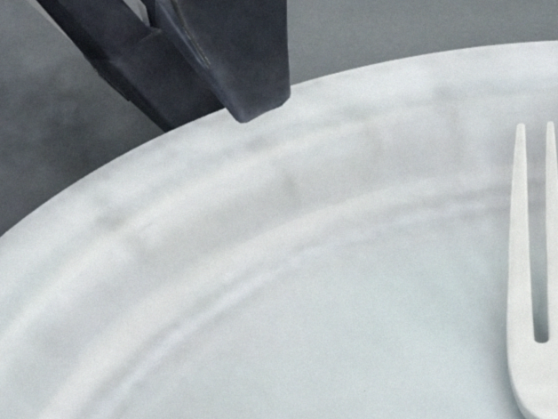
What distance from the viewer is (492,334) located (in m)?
0.386

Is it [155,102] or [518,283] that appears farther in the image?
[155,102]

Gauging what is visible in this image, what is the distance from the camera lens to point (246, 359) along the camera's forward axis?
38.7cm

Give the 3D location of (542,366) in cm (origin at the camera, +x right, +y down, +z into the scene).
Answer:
(4.7, 2.8, 37.1)

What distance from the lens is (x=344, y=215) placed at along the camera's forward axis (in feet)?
1.355

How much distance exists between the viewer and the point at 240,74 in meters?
0.386

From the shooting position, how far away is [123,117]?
453 mm

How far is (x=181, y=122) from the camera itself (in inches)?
16.81

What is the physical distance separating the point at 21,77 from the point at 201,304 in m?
0.096

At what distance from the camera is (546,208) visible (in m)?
0.388

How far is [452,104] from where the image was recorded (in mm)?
419

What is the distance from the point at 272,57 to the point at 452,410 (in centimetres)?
7.4

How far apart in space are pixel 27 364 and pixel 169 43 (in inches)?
3.40

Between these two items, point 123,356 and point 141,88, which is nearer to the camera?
point 123,356

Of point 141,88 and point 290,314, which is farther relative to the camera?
point 141,88

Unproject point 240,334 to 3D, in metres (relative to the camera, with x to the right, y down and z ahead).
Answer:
(-0.007, 0.024, 0.393)

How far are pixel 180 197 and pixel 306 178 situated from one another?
0.027 meters
